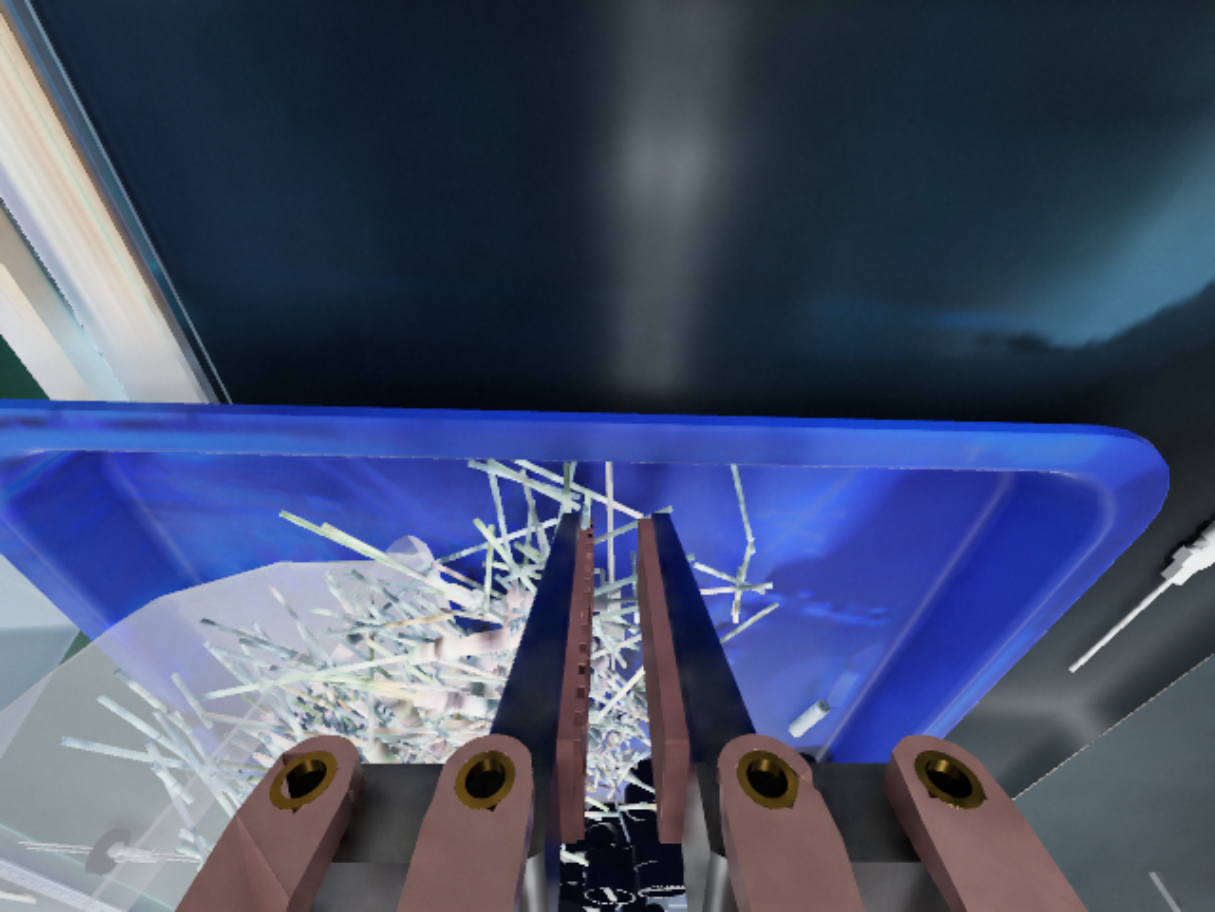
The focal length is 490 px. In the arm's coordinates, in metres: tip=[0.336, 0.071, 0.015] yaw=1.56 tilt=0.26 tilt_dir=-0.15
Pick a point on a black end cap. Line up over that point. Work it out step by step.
Black end cap: pixel (608, 890)
Spot straight below the gripper: (617, 494)
Error right in the picture ≈ -0.002 m
Error up in the picture ≈ -0.227 m
Picture right, in the arm's axes = (cos(yaw), sin(yaw)) = (cos(1.56), sin(1.56)) = (0.011, 1.000)
Picture up, in the arm's axes = (-sin(yaw), cos(yaw)) = (-1.000, 0.011)
Move = error right × picture right + error up × picture up = -0.002 × (0.011, 1.000) + (-0.227) × (-1.000, 0.011) = (0.227, -0.004) m
New position = tip + move = (0.336, 0.071) + (0.227, -0.004) = (0.563, 0.067) m
Distance to move = √(0.227² + (-0.004)²) = 0.227 m
Lined up to begin with (within 0.02 m)? 0.227 ≥ 0.02, so no
